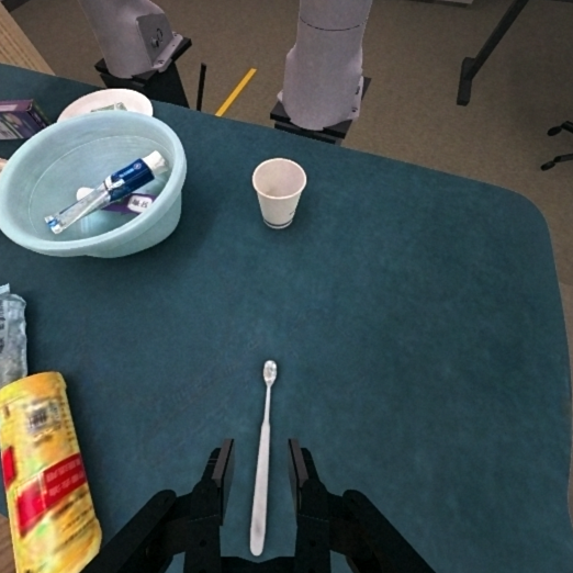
Q1. I'd like to know the distance between the white brush near (261, 496) and the white paper cup near (281, 200).
[1] 13.9 inches [2] 29.6 inches [3] 3.1 inches [4] 6.6 inches
A1. [1]

Q2. Depth to the purple toothpaste box near (15, 114), please.
[1] 6.7 inches [2] 55.8 inches [3] 13.6 inches [4] 27.6 inches
A2. [3]

Q3. Please tell me the depth of the white brush near (261, 496) as seen from the camera.
[1] 4.7 inches [2] 1.1 inches [3] 2.3 inches [4] 9.6 inches
A3. [4]

Q4. Give me the depth of the yellow bottle near (27, 407).
[1] 16.5 inches [2] 8.1 inches
A4. [2]

Q5. What's the camera depth reading for the spot at pixel (152, 87)?
[1] 19.3 inches [2] 40.3 inches
A5. [1]

Q6. How far away from the viewer does the white paper cup near (281, 200) sit?
[1] 11.4 inches [2] 88.7 inches [3] 44.7 inches [4] 22.5 inches
A6. [1]

Q7. How far is the spot at pixel (326, 80) from where the picture was taken?
[1] 14.8 inches [2] 6.7 inches
A7. [1]

Q8. Could you check which is nearer to the camera, the spot at pixel (276, 205) or the spot at pixel (334, 529)?
[1] the spot at pixel (276, 205) [2] the spot at pixel (334, 529)
A8. [2]

